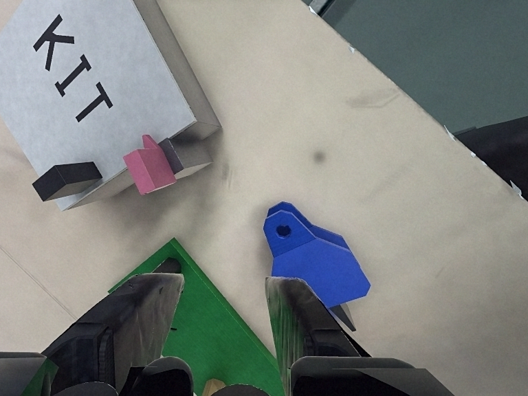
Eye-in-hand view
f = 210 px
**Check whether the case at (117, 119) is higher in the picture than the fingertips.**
yes

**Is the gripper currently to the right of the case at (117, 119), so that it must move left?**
yes

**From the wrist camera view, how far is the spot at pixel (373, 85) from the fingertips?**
5.8 in

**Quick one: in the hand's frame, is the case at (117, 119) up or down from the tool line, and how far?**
up: 3.2 in

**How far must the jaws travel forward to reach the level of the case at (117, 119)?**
1.5 in

